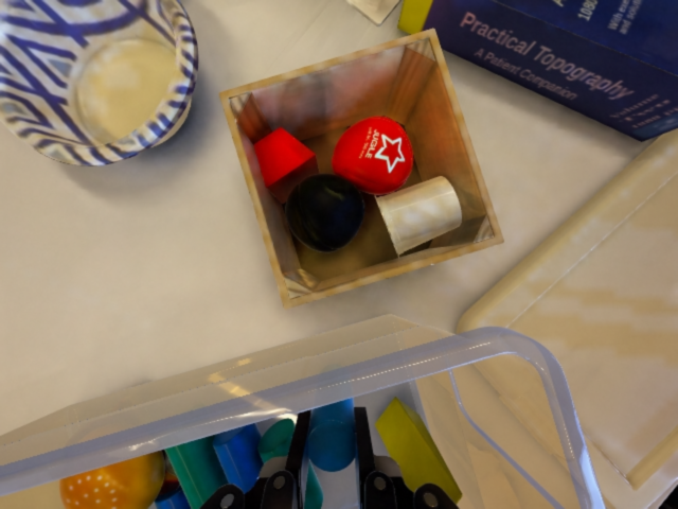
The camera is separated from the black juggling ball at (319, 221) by 12.5 cm.
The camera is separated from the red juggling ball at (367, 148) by 12.6 cm.
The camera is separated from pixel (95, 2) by 15.8 cm.
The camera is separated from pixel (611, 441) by 16.6 cm.
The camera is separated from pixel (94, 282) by 17.7 cm.
